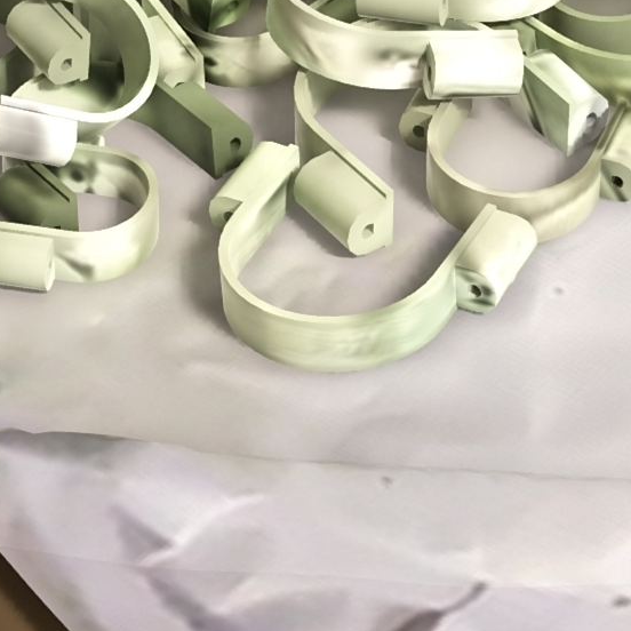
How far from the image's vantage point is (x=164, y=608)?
1.032m

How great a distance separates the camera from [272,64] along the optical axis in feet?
4.015

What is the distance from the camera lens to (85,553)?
105.0cm

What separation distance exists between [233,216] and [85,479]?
119 millimetres

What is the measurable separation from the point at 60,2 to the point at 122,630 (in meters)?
0.265

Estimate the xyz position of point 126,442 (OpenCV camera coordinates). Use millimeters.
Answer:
(-58, 39, 1080)

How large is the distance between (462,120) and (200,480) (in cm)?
19.9

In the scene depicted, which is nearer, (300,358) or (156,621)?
(156,621)

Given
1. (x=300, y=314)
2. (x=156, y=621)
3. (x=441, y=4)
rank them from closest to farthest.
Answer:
(x=156, y=621), (x=300, y=314), (x=441, y=4)

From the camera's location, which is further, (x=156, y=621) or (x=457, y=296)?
(x=457, y=296)

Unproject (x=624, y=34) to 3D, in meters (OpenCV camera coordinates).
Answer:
(0.108, -0.098, 1.221)

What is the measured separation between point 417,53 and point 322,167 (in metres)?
0.054

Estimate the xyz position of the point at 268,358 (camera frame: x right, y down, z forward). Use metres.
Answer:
(-0.015, 0.014, 1.124)

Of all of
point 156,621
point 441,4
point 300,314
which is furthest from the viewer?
point 441,4

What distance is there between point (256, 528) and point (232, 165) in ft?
0.585

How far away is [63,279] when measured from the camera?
1.155 m

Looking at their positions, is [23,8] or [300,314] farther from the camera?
[23,8]

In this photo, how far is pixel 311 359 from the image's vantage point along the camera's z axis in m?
1.116

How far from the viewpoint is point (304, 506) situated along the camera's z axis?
1.062 m

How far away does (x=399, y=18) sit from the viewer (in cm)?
120.2

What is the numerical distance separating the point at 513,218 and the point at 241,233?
89 millimetres

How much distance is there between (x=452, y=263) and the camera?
1.123 m

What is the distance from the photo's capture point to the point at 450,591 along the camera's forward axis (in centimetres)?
103.4
